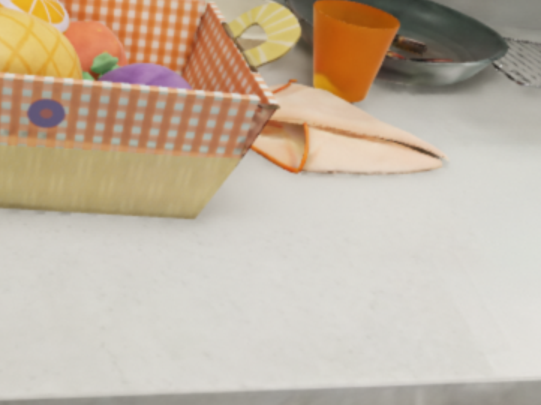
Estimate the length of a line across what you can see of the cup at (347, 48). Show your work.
Physical size ≈ 6.7 cm
Opposite edges: (313, 34), (381, 63)
Size in the image = √((381 − 313)² + (63 − 34)²) = 74 px
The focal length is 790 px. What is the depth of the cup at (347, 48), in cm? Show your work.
Distance = focal length × physical size ÷ size in the image = 790 × 6.7 ÷ 74 = 71.5 cm
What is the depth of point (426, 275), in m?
0.506
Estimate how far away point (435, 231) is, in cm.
55.7
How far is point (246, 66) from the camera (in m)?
0.510
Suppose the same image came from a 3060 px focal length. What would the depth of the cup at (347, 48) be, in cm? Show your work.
Distance = focal length × physical size ÷ size in the image = 3060 × 6.7 ÷ 74 = 277.1 cm
